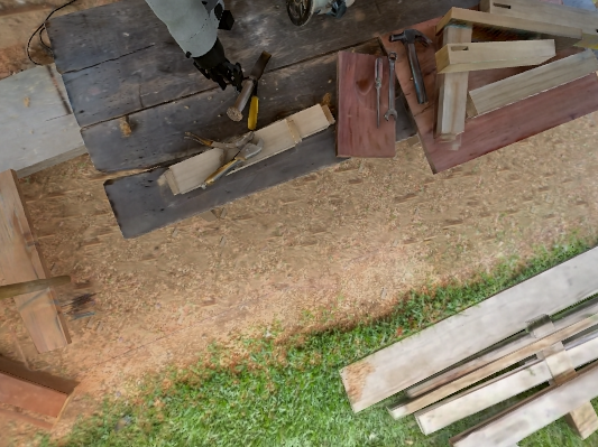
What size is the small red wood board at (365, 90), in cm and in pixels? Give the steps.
True size ≈ 35.0 cm
Opposite edges: (365, 54), (365, 157)
Size in pixels = 157 − 54 = 103 px
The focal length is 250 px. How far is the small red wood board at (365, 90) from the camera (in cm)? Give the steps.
Distance = focal length × true size / size in pixels = 250 × 35.0 / 103 = 85.0 cm
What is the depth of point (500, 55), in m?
0.81
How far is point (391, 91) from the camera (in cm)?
83.0
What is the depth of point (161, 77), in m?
0.80
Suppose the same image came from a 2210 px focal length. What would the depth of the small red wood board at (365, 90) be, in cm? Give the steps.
Distance = focal length × true size / size in pixels = 2210 × 35.0 / 103 = 751.0 cm
